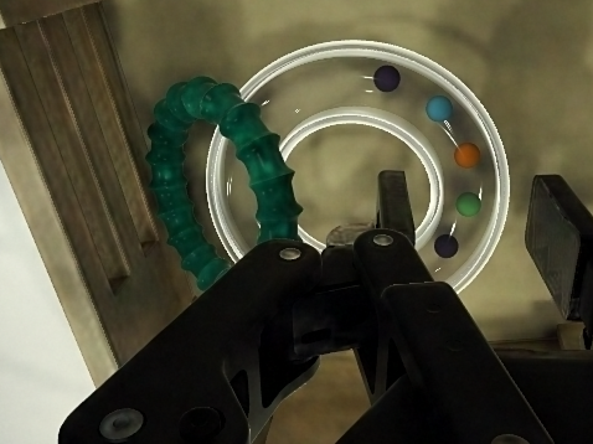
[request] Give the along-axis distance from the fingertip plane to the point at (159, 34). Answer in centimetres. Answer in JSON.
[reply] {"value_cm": 2.4}
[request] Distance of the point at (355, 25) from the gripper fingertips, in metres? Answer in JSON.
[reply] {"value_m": 0.054}
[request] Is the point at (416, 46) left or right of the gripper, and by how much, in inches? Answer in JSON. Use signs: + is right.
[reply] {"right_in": -0.5}
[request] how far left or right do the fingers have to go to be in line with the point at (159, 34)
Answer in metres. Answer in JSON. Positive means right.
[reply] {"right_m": -0.085}
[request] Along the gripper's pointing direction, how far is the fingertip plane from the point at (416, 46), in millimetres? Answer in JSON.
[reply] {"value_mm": 16}
